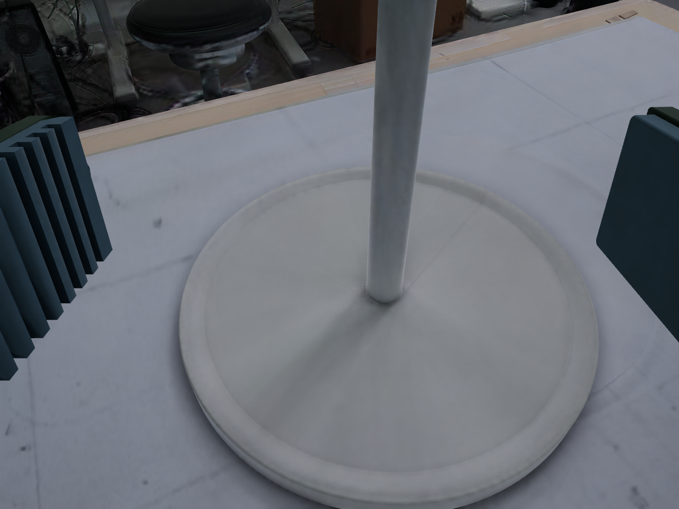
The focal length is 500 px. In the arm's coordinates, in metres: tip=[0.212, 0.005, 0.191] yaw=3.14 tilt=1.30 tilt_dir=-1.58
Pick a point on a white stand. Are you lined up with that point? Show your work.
White stand: pixel (285, 327)
Where the gripper would land, going straight down: (348, 490)
Offset right in the image ≈ -0.030 m
Offset up in the image ≈ 0.077 m
Image right, in the arm's axes = (cos(yaw), sin(yaw)) = (cos(3.14), sin(3.14)) = (-1.000, 0.002)
Image up, in the arm's axes = (-sin(yaw), cos(yaw)) = (-0.002, -1.000)
Move = offset right × image right + offset up × image up = -0.030 × (-1.000, 0.002) + 0.077 × (-0.002, -1.000) = (0.030, -0.077) m
Target = tip + move = (0.212, 0.005) + (0.030, -0.077) = (0.242, -0.072) m
Distance to move = √(0.030² + (-0.077)²) = 0.083 m
Lined up (within 0.02 m)? 0.083 ≥ 0.02, so no
